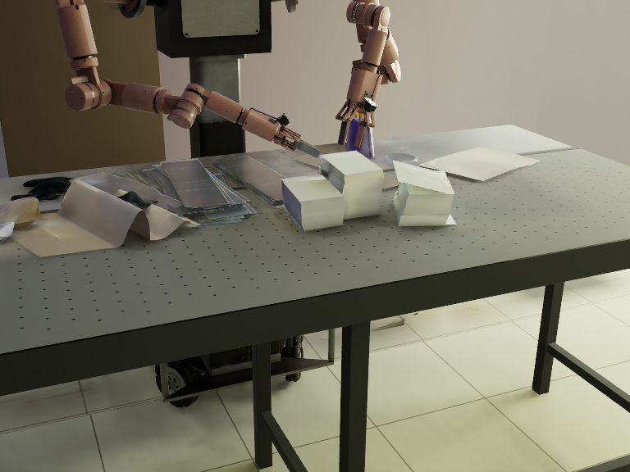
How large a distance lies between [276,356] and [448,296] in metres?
1.047

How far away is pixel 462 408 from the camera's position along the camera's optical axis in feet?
7.921

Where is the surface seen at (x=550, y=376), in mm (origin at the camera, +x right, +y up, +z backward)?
(772, -460, -2476)

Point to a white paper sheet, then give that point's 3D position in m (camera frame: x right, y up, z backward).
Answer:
(477, 169), at (0.428, 0.176, -1.988)

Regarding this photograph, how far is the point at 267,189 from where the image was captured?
1.798 metres

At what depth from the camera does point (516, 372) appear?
261.4cm

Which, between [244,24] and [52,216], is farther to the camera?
[244,24]

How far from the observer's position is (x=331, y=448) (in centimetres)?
222.3

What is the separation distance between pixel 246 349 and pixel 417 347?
73.5 centimetres

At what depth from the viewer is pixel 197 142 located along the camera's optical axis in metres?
2.219

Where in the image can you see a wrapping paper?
[87,212]

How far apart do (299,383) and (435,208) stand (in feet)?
3.731

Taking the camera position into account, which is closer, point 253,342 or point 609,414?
point 253,342

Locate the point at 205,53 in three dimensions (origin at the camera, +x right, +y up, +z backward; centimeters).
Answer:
(-30.1, 50.2, -207.8)

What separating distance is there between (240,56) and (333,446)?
1164 mm

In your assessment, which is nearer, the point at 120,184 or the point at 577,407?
the point at 120,184

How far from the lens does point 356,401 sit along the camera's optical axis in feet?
4.738

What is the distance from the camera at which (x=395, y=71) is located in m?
2.142

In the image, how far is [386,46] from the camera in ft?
6.645
